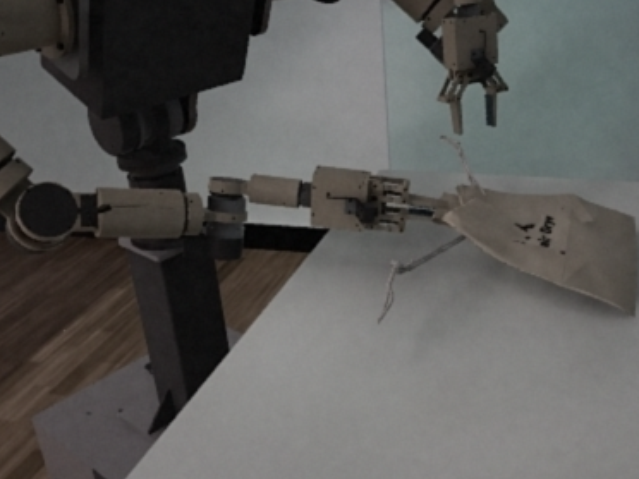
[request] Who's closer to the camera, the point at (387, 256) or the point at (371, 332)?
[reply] point at (371, 332)
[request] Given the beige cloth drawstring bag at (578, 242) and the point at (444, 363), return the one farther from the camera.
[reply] beige cloth drawstring bag at (578, 242)
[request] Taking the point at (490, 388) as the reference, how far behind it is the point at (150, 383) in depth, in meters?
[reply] 0.901
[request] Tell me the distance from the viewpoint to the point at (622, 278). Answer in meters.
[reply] 0.992
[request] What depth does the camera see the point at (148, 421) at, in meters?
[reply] 1.605
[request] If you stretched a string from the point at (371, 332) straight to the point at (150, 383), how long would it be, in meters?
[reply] 0.916
